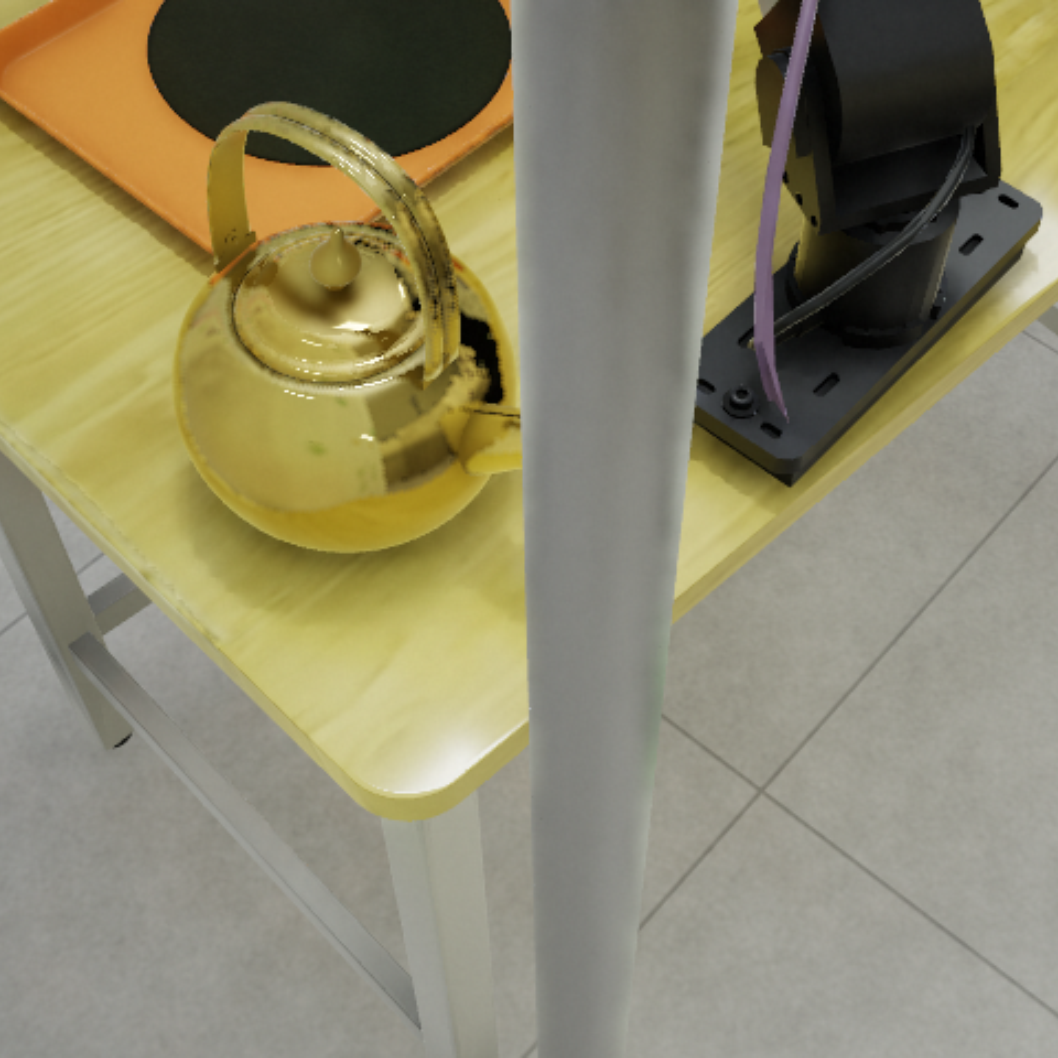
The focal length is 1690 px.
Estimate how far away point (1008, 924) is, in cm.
139.0
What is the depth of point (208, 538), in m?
0.673
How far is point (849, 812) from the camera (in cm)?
143.9
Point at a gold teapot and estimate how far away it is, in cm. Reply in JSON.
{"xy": [375, 479], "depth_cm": 61.7}
